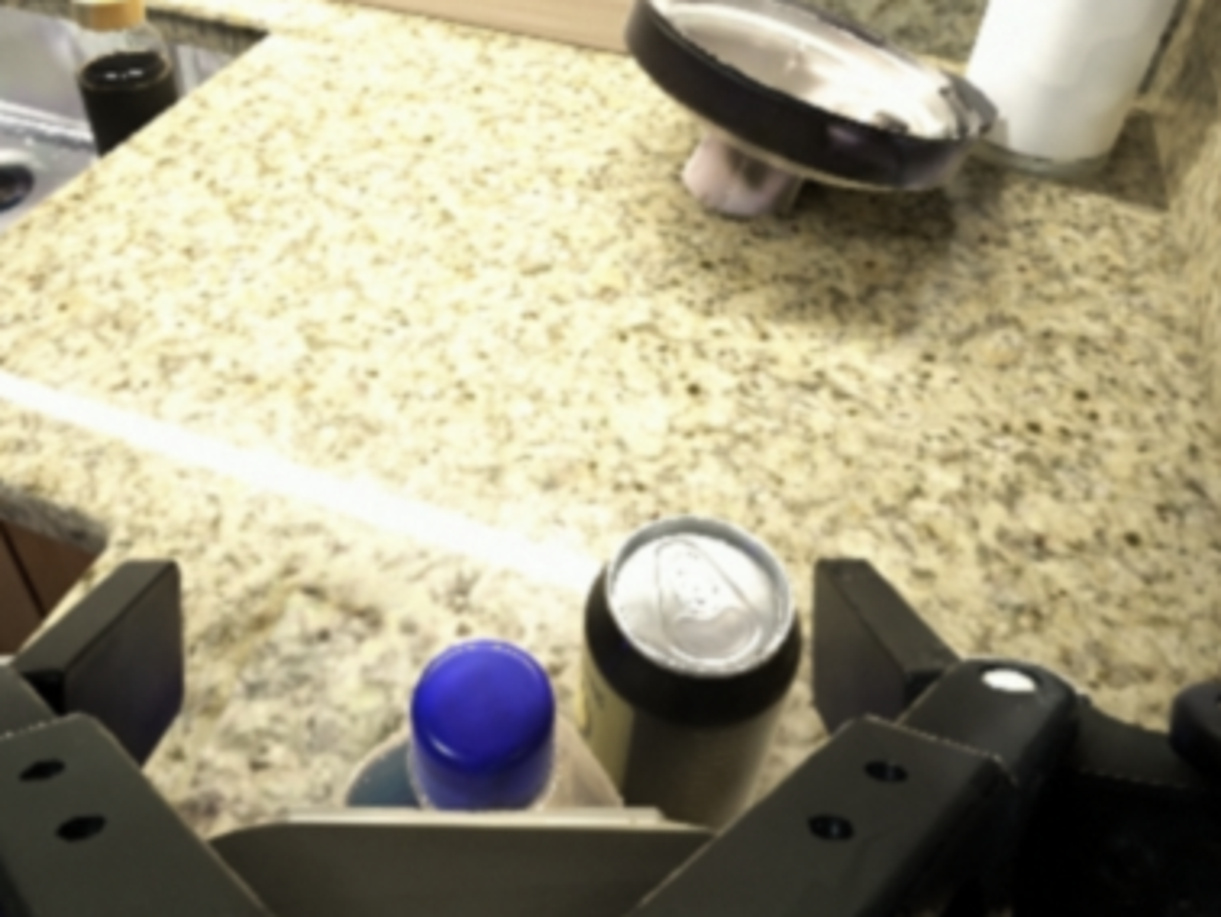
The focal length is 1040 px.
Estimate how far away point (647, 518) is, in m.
0.477
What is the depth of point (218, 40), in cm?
88.5
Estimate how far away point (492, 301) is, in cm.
59.4
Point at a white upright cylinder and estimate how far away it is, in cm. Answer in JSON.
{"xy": [1074, 169], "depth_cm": 70.7}
